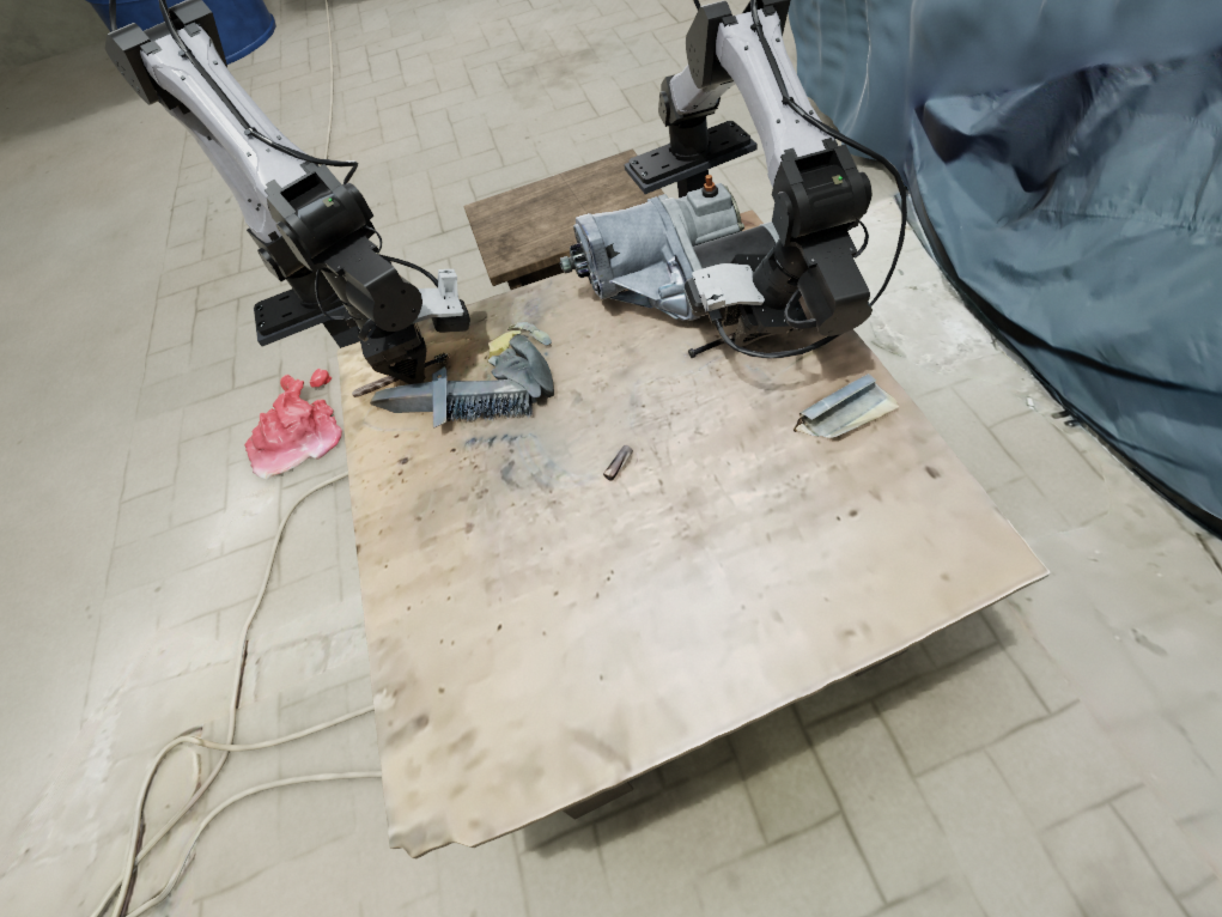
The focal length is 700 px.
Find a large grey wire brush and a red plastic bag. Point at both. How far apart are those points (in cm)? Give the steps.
Large grey wire brush: at (492, 394), depth ≈ 86.1 cm
Red plastic bag: at (283, 433), depth ≈ 145.3 cm
Offset across the image ≈ 57.7 cm
Depth offset = 145.3 − 86.1 = 59.2 cm
Straight-line distance = √(offset across the image² + depth offset²) = √(57.7² + 59.2²) = 82.7 cm
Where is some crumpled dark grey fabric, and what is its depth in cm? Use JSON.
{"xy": [506, 363], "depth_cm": 89.7}
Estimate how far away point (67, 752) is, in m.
1.142
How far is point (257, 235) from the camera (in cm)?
90.8
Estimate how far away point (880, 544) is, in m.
0.703
